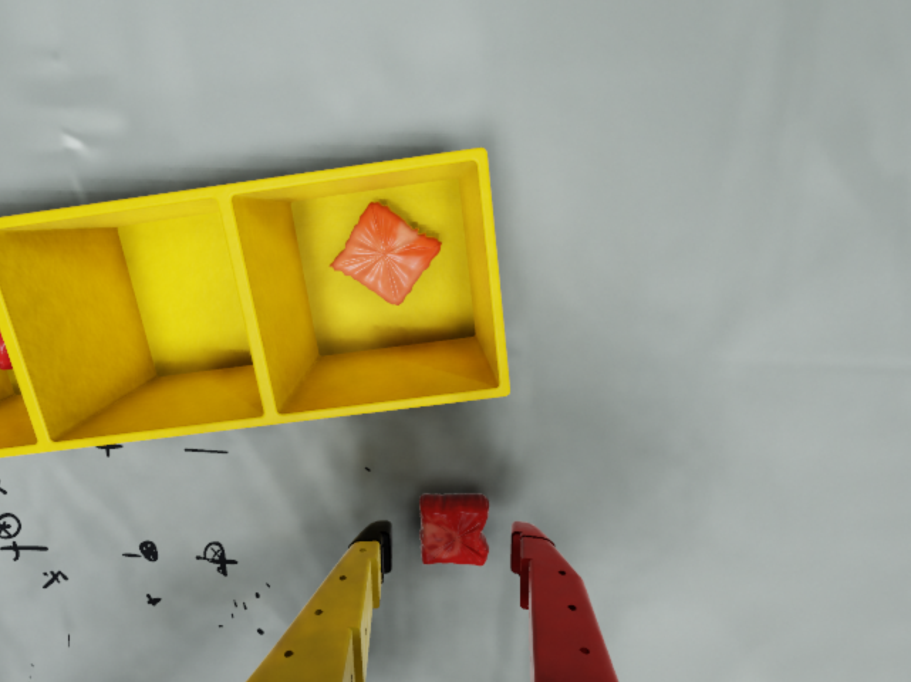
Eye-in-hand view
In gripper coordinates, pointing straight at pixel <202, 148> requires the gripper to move up.
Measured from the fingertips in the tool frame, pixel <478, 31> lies 1 centimeter right, 13 centimeters up and 1 centimeter forward.
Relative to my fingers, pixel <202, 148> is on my left.
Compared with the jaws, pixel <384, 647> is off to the left.
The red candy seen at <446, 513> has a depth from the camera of 13 centimeters.
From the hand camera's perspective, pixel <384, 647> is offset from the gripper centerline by 6 centimeters down.
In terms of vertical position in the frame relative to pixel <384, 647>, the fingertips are further up.
